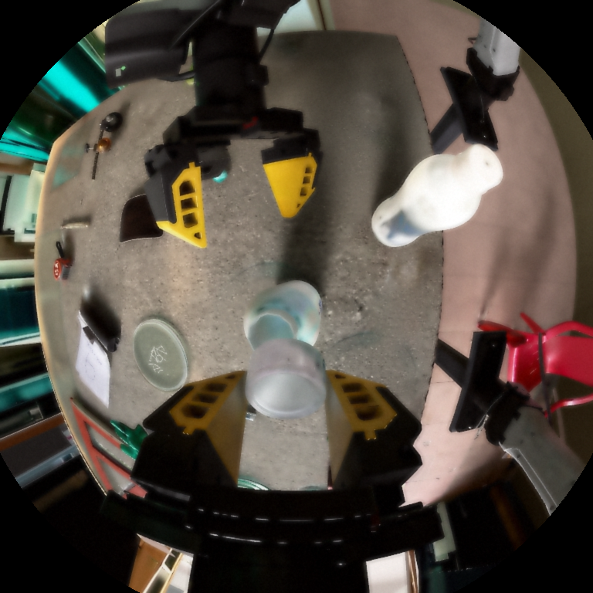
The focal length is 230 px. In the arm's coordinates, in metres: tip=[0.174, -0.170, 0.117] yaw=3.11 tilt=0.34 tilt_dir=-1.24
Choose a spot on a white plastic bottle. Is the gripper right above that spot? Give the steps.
White plastic bottle: pixel (406, 217)
Where the gripper would land: (300, 342)
Offset right in the picture: about 0.098 m
Offset up in the picture: about 0.113 m
Picture right, in the arm's axes = (cos(yaw), sin(yaw)) = (cos(3.11), sin(3.11)) = (-1.000, 0.032)
Picture up, in the arm's axes = (-sin(yaw), cos(yaw)) = (-0.032, -1.000)
Move = offset right * picture right + offset up * picture up = 0.098 * (-1.000, 0.032) + 0.113 * (-0.032, -1.000) = (-0.102, -0.110) m
New position = tip + move = (0.174, -0.170) + (-0.102, -0.110) = (0.072, -0.280) m
Length of the move = sqrt((-0.102)^2 + (-0.110)^2) = 0.150 m
Lined up (within 0.02 m)? 0.150 >= 0.02, so no
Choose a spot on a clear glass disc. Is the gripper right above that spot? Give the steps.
Clear glass disc: pixel (156, 342)
Where the gripper would land: (300, 342)
Offset right in the picture: about -0.285 m
Offset up in the picture: about -0.065 m
Picture right, in the arm's axes = (cos(yaw), sin(yaw)) = (cos(3.11), sin(3.11)) = (-1.000, 0.032)
Picture up, in the arm's axes = (-sin(yaw), cos(yaw)) = (-0.032, -1.000)
Move = offset right * picture right + offset up * picture up = -0.285 * (-1.000, 0.032) + (-0.065) * (-0.032, -1.000) = (0.287, 0.056) m
New position = tip + move = (0.174, -0.170) + (0.287, 0.056) = (0.461, -0.114) m
Length of the move = sqrt(0.287^2 + 0.056^2) = 0.292 m
Lined up (within 0.02 m)? 0.292 >= 0.02, so no
